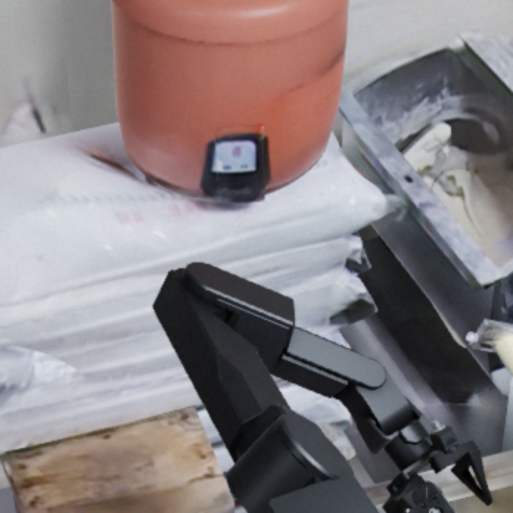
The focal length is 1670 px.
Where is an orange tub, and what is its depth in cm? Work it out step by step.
Location: (195, 43)
Edge pixels: (113, 63), (344, 63)
Size in the image = 344 − 113 = 231 px
Physical size ≈ 39.2 cm
Distance = focal length × physical size / size in the image = 1670 × 39.2 / 231 = 283.4 cm
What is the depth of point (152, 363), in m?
2.94
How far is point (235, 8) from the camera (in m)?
2.63
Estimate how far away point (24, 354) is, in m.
2.81
